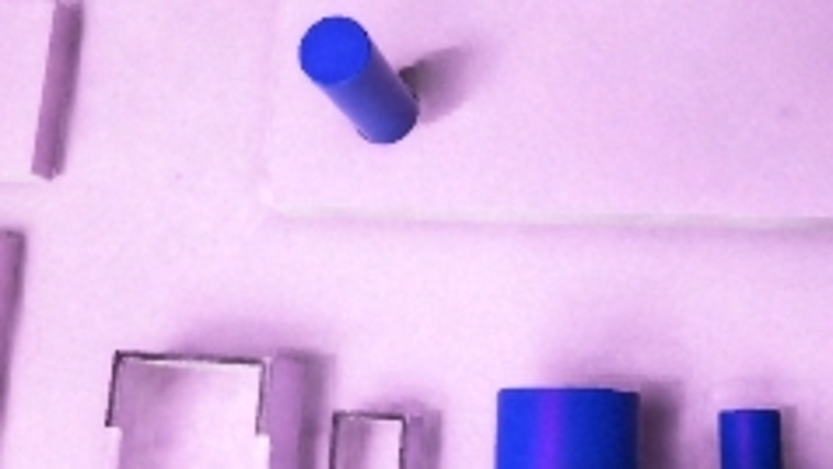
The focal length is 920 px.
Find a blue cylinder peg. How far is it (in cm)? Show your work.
Pixel: (362, 78)
Edge pixels: (336, 105), (384, 56)
Size in the image = √((384 − 336)² + (105 − 56)²) = 69 px
Physical size ≈ 1.5 cm
Depth = focal length × physical size ÷ size in the image = 920 × 1.5 ÷ 69 = 20.0 cm
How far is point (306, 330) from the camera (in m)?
0.233
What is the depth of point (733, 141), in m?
0.213
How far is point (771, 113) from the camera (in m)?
0.213
